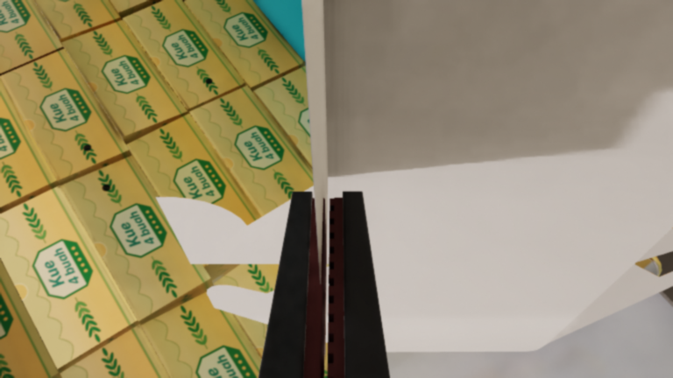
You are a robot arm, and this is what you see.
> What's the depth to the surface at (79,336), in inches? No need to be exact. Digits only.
16
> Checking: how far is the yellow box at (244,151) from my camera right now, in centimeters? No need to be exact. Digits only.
49
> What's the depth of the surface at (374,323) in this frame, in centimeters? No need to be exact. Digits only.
9
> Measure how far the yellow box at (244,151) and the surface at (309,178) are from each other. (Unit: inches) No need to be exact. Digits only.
3
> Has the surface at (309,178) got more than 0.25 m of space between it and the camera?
Yes
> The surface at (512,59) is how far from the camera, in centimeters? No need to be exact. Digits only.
14
